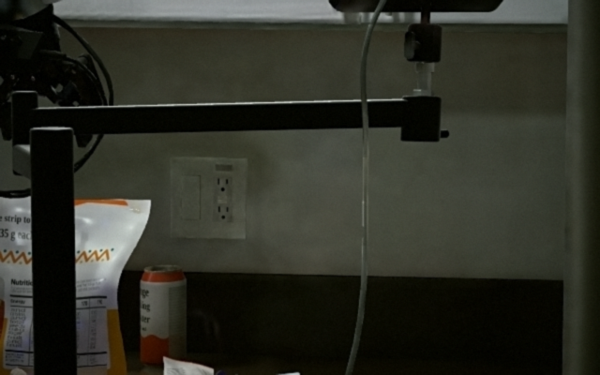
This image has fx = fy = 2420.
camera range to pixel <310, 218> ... 10.2 feet.
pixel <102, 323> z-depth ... 8.4 feet.
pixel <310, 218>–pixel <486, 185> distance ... 0.8 feet.
